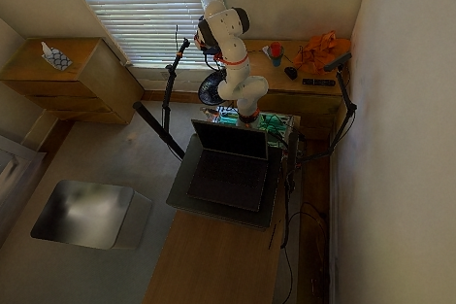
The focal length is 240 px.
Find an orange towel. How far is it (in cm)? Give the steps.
Position in the image: (312, 51)
Edge pixels: (306, 72), (335, 37)
Size in pixels = √((335 - 306)² + (72 - 37)²) = 45 px
Physical size ≈ 29.7 cm
Depth = focal length × physical size / size in pixels = 240 × 29.7 / 45 = 158.4 cm
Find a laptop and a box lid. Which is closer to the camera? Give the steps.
Laptop: pixel (228, 170), depth ≈ 118.5 cm
Box lid: pixel (93, 213), depth ≈ 172.7 cm
Comparison: 118.5 < 172.7
Closer: laptop
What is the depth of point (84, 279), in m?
1.830
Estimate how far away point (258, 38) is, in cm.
192.9
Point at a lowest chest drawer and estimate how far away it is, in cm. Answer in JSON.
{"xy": [105, 116], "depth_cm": 239.1}
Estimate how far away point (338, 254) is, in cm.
160.7
